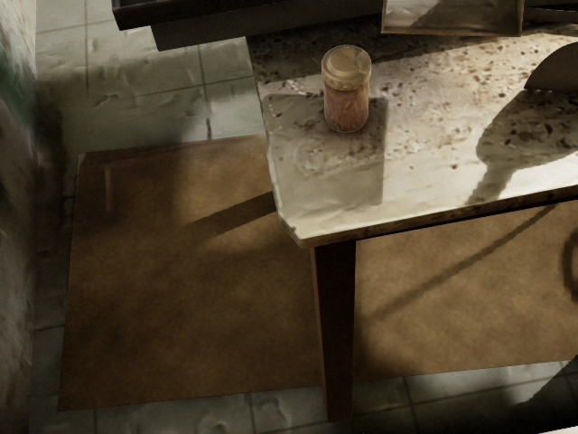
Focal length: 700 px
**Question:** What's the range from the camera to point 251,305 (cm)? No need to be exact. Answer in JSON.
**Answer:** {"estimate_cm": 143}

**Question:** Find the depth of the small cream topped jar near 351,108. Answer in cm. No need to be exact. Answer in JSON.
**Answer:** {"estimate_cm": 69}

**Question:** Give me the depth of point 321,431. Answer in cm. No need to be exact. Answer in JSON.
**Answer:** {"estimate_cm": 128}

